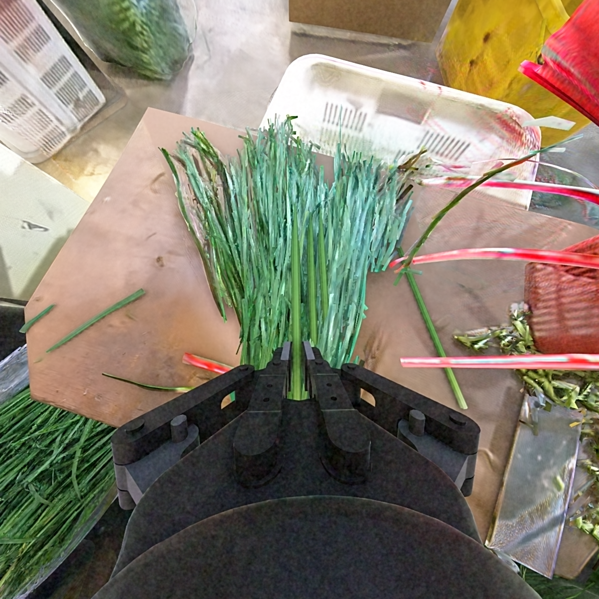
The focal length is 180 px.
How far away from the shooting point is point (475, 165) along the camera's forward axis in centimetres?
38.2

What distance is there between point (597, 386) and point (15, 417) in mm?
1026

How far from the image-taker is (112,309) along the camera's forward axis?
0.740ft

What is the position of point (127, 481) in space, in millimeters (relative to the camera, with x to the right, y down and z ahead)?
(-55, 58, 58)

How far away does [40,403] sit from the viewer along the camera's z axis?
407 mm

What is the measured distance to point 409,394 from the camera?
81mm

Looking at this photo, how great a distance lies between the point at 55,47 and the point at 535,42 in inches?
55.82

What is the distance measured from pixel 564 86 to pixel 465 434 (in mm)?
222

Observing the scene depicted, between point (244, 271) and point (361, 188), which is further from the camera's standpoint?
point (361, 188)

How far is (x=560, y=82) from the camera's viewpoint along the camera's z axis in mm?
117

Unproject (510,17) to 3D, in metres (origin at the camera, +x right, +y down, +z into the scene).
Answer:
(0.642, -0.860, 0.552)

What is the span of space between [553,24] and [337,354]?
3.245 feet

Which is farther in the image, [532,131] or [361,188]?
[532,131]

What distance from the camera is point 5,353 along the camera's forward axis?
524 millimetres

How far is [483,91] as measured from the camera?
2.104 feet

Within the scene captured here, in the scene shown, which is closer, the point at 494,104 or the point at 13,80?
the point at 494,104

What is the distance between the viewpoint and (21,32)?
52.0 cm
